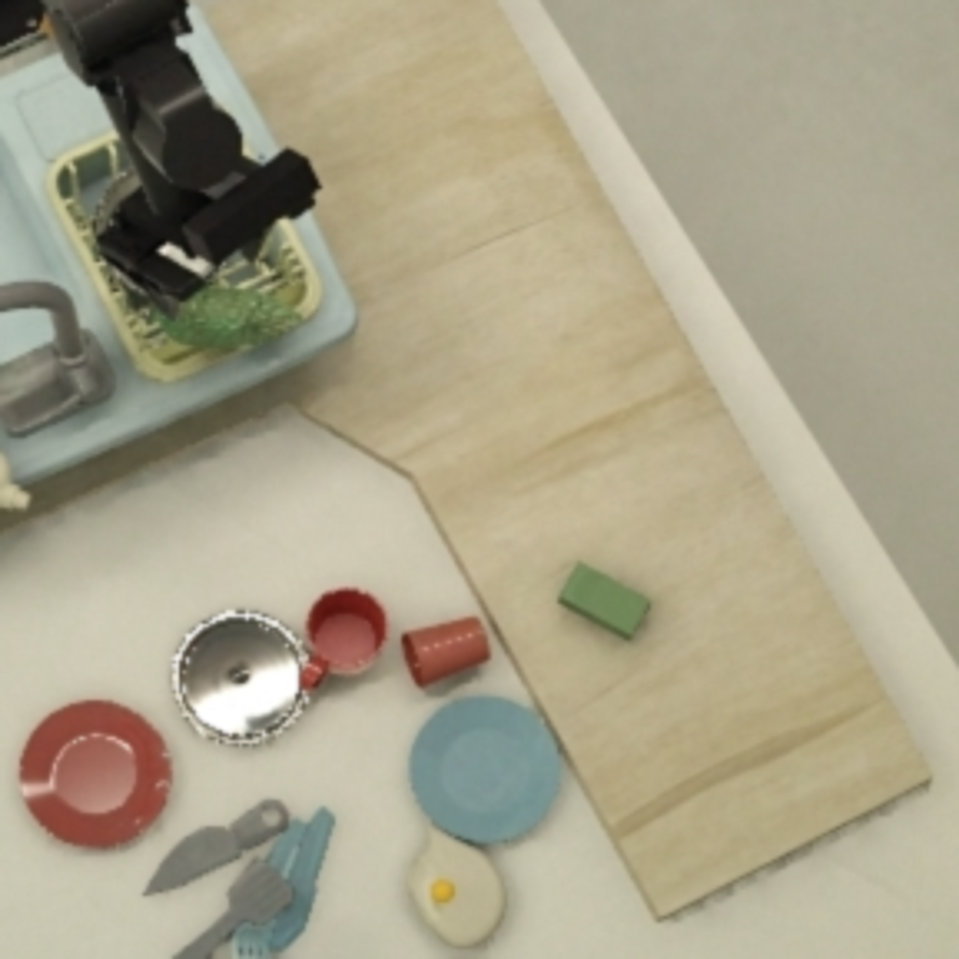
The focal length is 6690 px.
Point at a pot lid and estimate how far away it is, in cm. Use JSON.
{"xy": [217, 665], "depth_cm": 464.7}
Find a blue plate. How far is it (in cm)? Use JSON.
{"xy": [486, 791], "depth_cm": 462.2}
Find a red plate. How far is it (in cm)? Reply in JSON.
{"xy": [87, 791], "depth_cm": 461.6}
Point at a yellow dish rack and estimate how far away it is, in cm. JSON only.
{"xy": [170, 363], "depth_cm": 465.7}
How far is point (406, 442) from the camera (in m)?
4.693
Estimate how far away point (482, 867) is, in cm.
459.6
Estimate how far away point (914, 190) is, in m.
5.559
